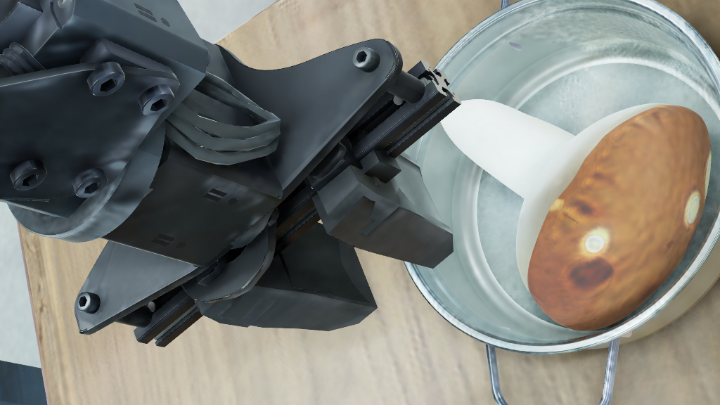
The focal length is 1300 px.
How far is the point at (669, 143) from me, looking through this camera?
32.2 cm
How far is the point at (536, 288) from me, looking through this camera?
33.2 cm
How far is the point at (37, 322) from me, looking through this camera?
48.6 cm
